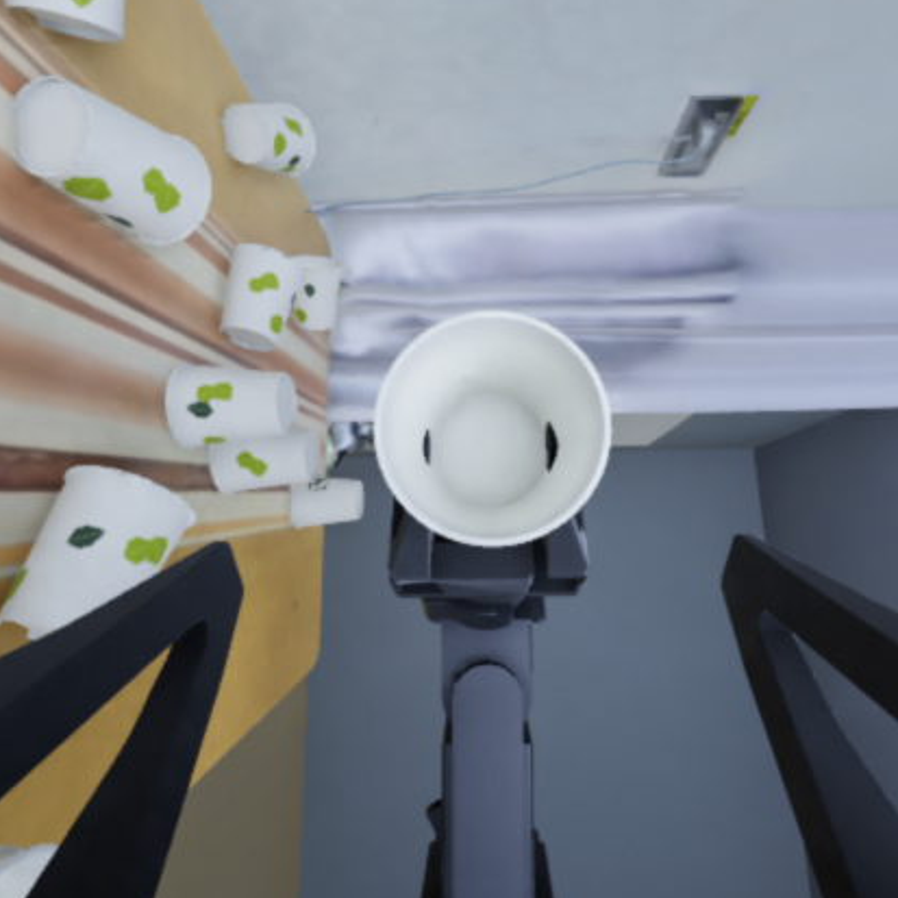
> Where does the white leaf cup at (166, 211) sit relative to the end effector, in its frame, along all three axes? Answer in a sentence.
The fingertips will meet the white leaf cup at (166, 211) after a gripper-frame move of 0.195 m to the left, 0.020 m up and 0.290 m forward.
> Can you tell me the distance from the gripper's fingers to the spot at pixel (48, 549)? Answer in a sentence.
The gap between the jaw tips and the spot at pixel (48, 549) is about 0.282 m.
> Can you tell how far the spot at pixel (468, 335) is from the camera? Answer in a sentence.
Seen from the camera, the spot at pixel (468, 335) lies at a depth of 0.185 m.
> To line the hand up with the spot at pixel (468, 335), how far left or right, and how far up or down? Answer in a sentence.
To face the spot at pixel (468, 335) head-on, the hand should translate 0.004 m to the left and 0.012 m up.
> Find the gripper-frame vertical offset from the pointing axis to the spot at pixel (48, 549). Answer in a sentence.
The up/down offset of the spot at pixel (48, 549) from the tool axis, in gripper coordinates, is 0.117 m down.
